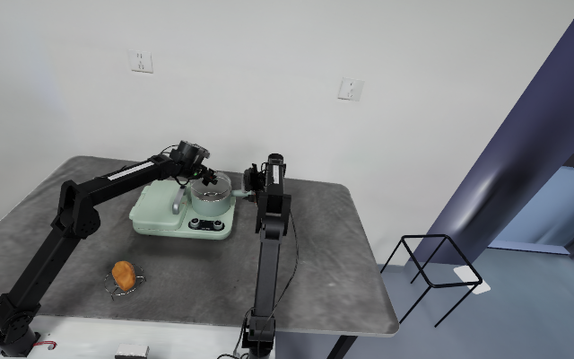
- Please give distance of the surface at [465, 35] from the brown potato at [120, 275].
[A] 2199 mm
[B] 690 mm
[C] 1494 mm
[D] 1015 mm
- C
- depth of the surface at [465, 35]
[A] 1818 mm
[B] 668 mm
[C] 1102 mm
[D] 405 mm
- C
- For this image, determine the depth of the brown potato at [120, 275].
[A] 182 mm
[B] 85 mm
[C] 844 mm
[D] 392 mm
- C
